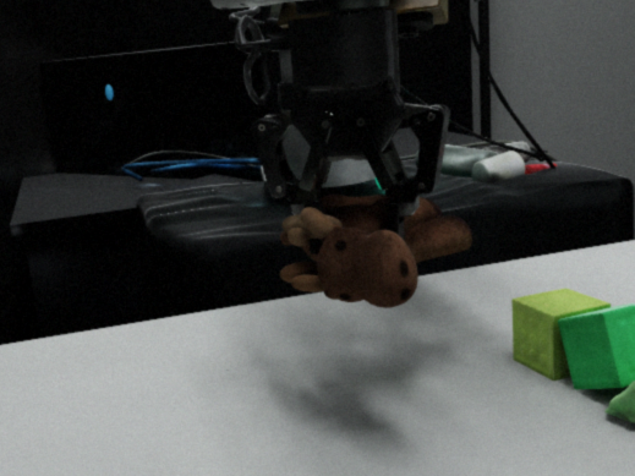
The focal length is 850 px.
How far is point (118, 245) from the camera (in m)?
1.834
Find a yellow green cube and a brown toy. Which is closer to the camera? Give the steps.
Yellow green cube: at (536, 327), depth ≈ 68.1 cm
Brown toy: at (361, 242), depth ≈ 56.0 cm
Compare the depths: 56.0 < 68.1
Answer: brown toy
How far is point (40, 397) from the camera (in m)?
0.749
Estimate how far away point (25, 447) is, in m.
0.656
